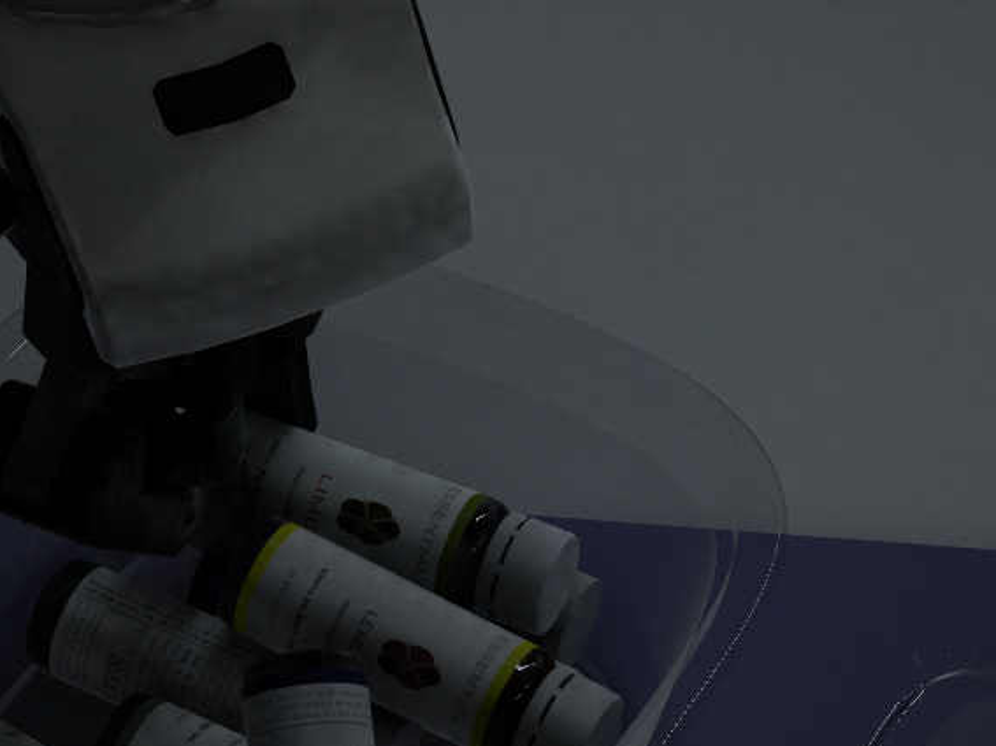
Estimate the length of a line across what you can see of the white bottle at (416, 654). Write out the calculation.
Actual size ≈ 6.4 cm
Edge pixels: (233, 561), (525, 709)
Size in pixels = √((525 − 233)² + (709 − 561)²) = 327 px
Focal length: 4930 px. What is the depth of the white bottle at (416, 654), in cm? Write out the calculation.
Distance = focal length × actual size / size in pixels = 4930 × 6.4 / 327 = 96.5 cm
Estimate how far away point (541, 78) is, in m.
1.114
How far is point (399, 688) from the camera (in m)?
0.934
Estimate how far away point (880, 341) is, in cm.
106.0
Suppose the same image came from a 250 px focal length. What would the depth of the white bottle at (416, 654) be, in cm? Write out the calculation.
Distance = focal length × actual size / size in pixels = 250 × 6.4 / 327 = 4.9 cm
